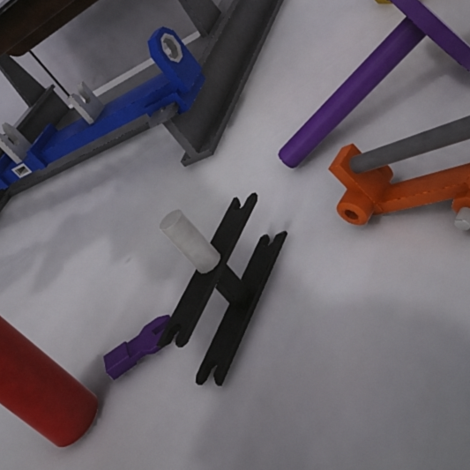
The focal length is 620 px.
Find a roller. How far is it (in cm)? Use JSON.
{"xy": [48, 406], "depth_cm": 28.4}
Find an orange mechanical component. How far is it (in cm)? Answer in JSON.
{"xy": [370, 195], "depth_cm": 26.8}
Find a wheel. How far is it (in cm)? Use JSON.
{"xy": [347, 96], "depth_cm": 32.3}
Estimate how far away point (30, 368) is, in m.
0.279
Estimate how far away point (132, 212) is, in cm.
45.6
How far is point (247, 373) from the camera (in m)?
0.257
